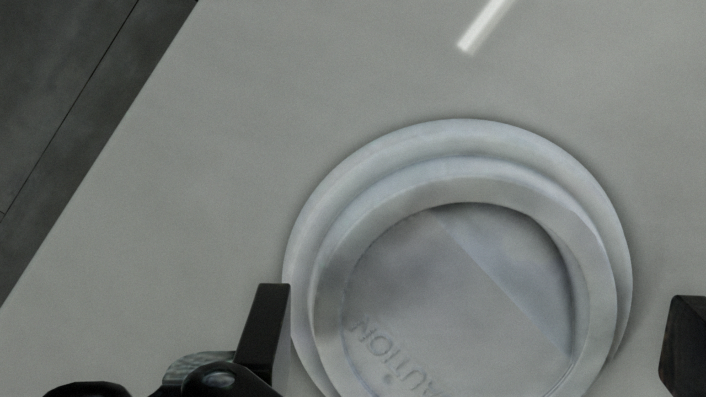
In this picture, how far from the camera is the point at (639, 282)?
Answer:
180 millimeters from the camera.
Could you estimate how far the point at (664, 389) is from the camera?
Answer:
The point at (664, 389) sits about 189 millimeters away.
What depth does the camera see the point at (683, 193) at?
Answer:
The depth is 173 millimeters.
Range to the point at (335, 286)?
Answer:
Maybe 161 millimeters.
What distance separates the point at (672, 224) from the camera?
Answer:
It's about 176 millimeters away.
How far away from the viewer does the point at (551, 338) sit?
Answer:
The point at (551, 338) sits about 166 millimeters away.
